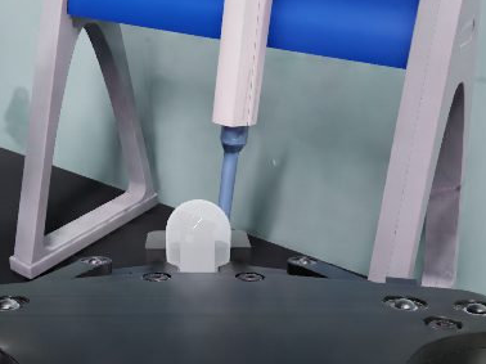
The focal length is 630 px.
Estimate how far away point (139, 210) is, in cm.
60.4
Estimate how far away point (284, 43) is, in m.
0.378
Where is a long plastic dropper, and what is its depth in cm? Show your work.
Position in the image: (194, 236)
Edge pixels: (165, 236), (229, 236)
Span in the image = 229 - 165 = 64 px
Actual span ~ 1.4 cm
Depth = focal length * actual span / span in the image = 630 * 1.4 / 64 = 13.8 cm
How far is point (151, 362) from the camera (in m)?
0.075
